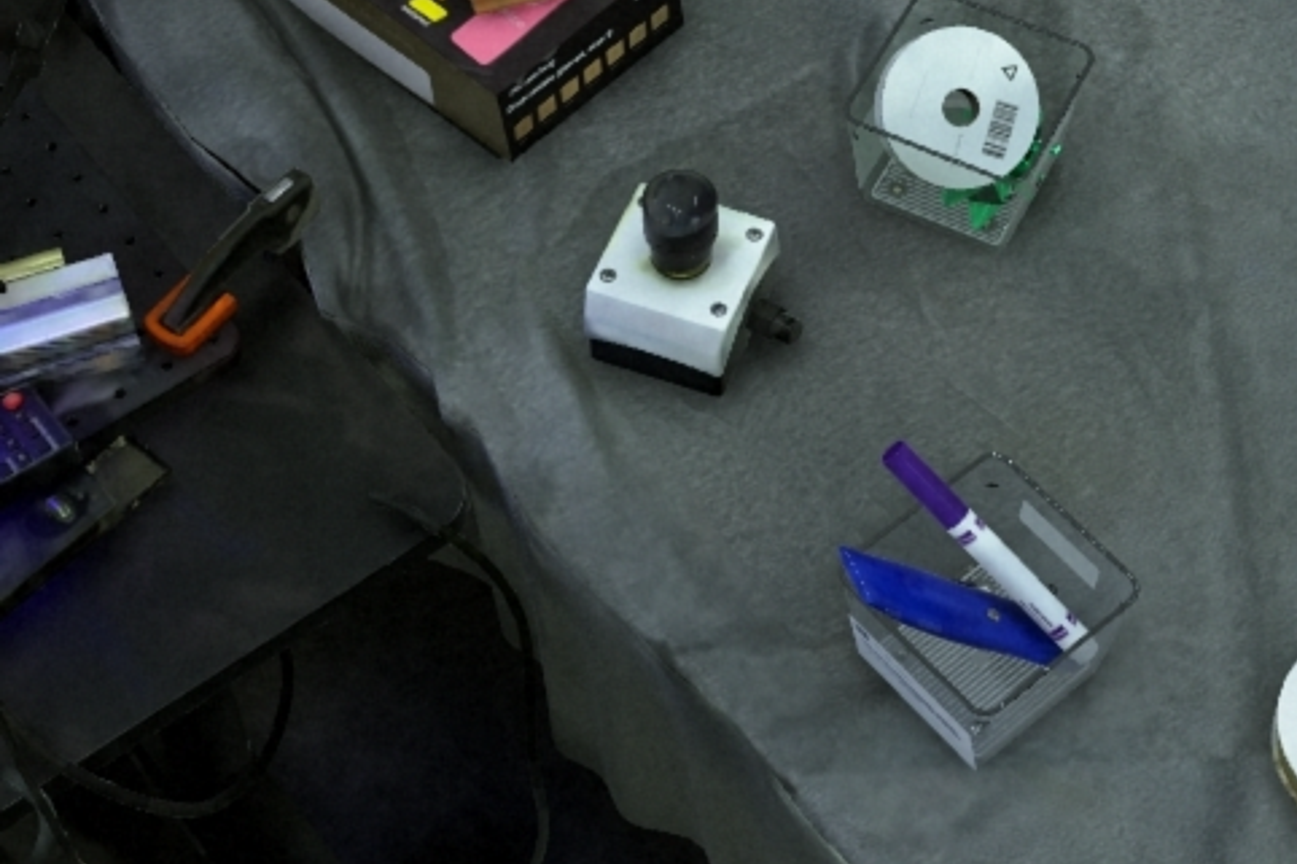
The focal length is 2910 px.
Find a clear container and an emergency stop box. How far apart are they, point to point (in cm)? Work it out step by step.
Clear container: at (948, 189), depth ~ 146.6 cm
Emergency stop box: at (687, 302), depth ~ 140.3 cm
Offset in the image plane ~ 13.5 cm
Depth offset = 146.6 - 140.3 = 6.3 cm
Straight-line distance = sqrt(offset in the image plane**2 + depth offset**2) = sqrt(13.5**2 + 6.3**2) = 14.9 cm
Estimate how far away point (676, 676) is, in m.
1.342
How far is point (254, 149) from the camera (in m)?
1.481
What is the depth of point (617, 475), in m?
1.404
